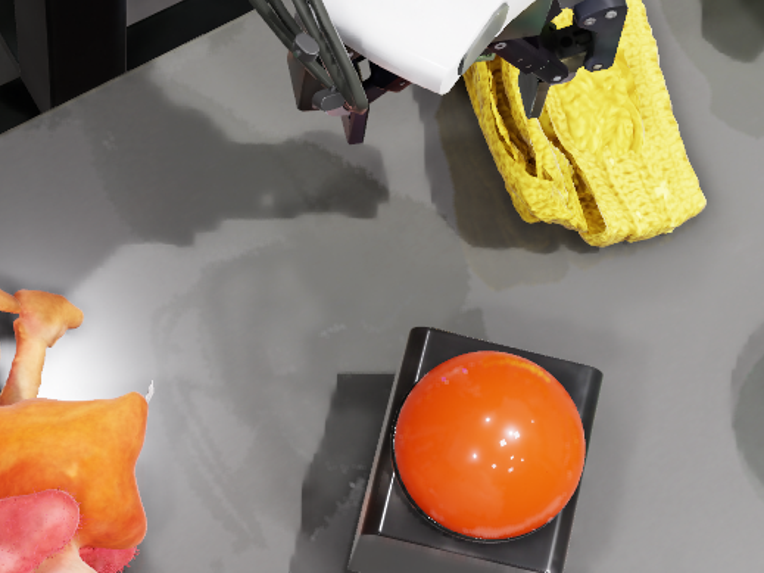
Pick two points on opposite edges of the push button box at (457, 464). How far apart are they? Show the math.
Real size ≈ 9.7 cm
Edges: (376, 445), (579, 494)
Size in the image = √((579 − 376)² + (494 − 445)²) = 209 px
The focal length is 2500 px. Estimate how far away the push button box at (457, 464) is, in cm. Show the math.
Distance = focal length × real size / size in the image = 2500 × 9.7 / 209 = 116.0 cm
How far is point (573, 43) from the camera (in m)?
1.120
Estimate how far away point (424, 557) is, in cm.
116.2
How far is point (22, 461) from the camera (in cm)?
112.5
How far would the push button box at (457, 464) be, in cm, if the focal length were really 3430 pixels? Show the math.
Distance = focal length × real size / size in the image = 3430 × 9.7 / 209 = 159.2 cm
